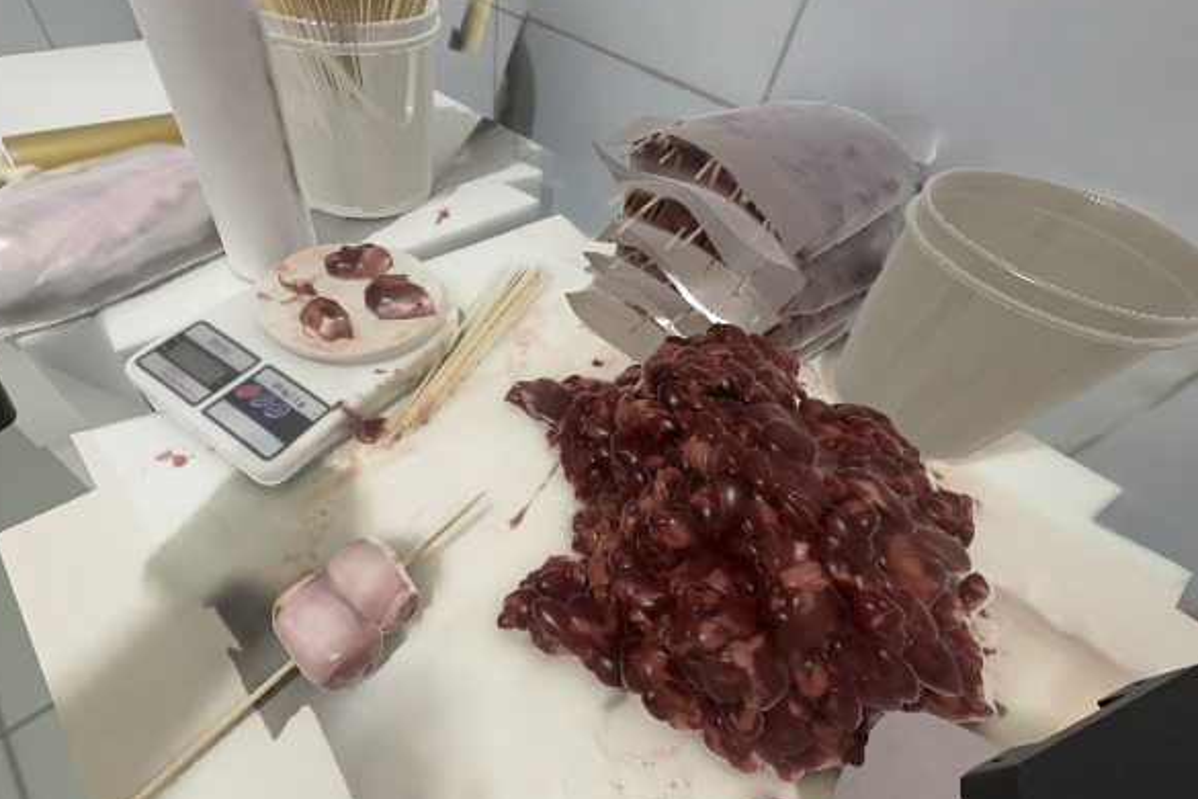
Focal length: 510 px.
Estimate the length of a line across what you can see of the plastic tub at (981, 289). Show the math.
Actual span: about 19.7 cm
Edges: (988, 446), (1099, 194)
Apparent span = sqrt((1099 - 988)^2 + (446 - 194)^2) = 275 px
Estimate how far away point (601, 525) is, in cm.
32.6
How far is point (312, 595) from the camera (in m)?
0.264
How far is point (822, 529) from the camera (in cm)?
25.9
